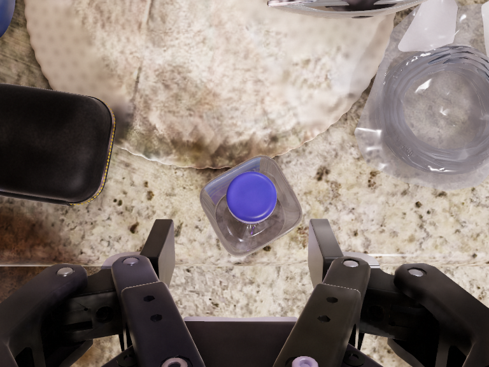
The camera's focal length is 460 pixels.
What distance along the pointing axis separates the jaws from the surface at (327, 216) in cm?

23.9 cm

Lateral shift needed to align the end effector with the surface at (84, 143) in cm?

13.8 cm to the left

quick check: the surface at (327, 216) left or right of the tool tip

Right

Tell me how much farther the gripper must advance to line up with the surface at (84, 143). (Unit: cm)

21.2 cm

Up or down, and how much, to bring the fingers in line with the surface at (242, 20) in the wrist camera picture in cm?

9.9 cm up

Tell me the distance from the camera to the surface at (242, 20). (Unit: cm)

46.9 cm

